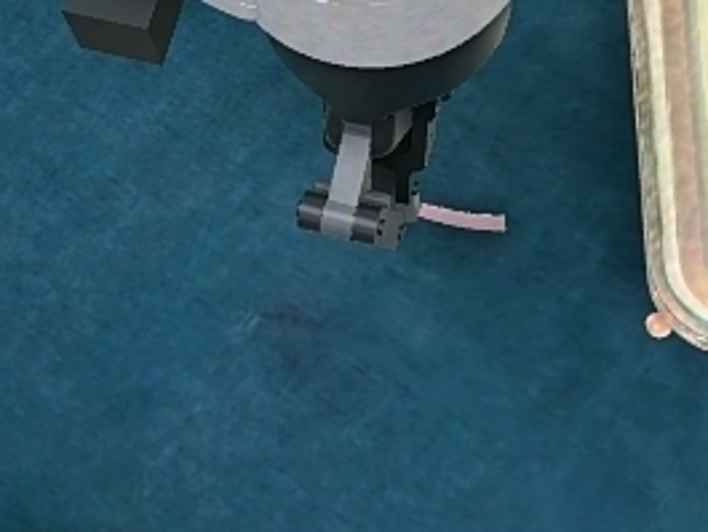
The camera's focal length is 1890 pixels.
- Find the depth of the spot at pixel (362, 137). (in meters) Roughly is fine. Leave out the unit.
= 0.57
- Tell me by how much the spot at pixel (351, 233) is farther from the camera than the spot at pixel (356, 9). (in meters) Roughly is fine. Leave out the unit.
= 0.10
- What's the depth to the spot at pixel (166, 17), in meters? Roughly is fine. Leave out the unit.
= 0.53
